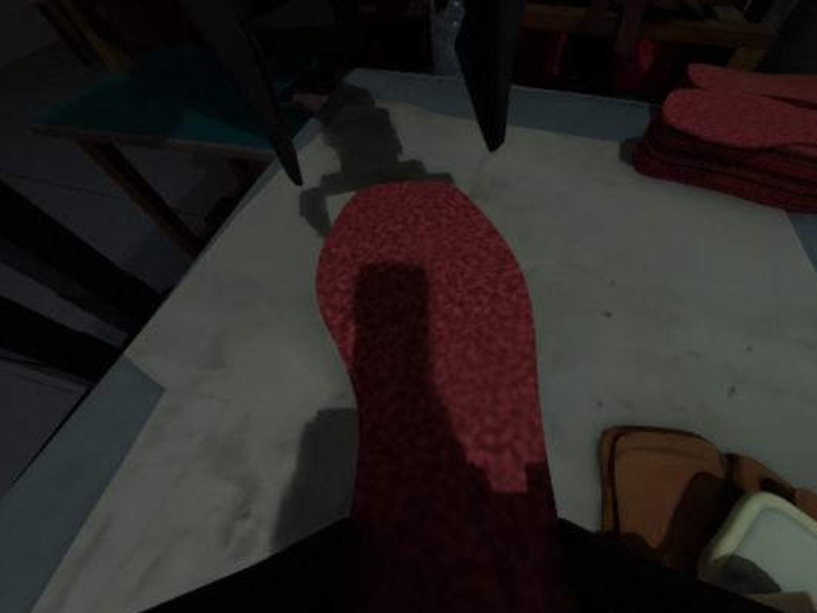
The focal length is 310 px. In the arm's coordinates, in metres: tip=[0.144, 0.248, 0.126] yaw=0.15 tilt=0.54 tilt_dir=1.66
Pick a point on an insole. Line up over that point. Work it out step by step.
Insole: at (816, 154)
Spot straight below the gripper: (442, 519)
Gap right in the picture ≈ 0.343 m
Gap up in the picture ≈ 0.279 m
Picture right, in the arm's axes = (cos(yaw), sin(yaw)) = (cos(0.15), sin(0.15)) = (0.989, 0.149)
Picture up, in the arm's axes = (-sin(yaw), cos(yaw)) = (-0.149, 0.989)
Move = gap right * picture right + gap up * picture up = 0.343 * (0.989, 0.149) + 0.279 * (-0.149, 0.989) = (0.298, 0.327) m
New position = tip + move = (0.144, 0.248) + (0.298, 0.327) = (0.442, 0.575) m
Length of the move = sqrt(0.298^2 + 0.327^2) = 0.442 m
Lined up already (within 0.02 m)? 0.442 >= 0.02, so no
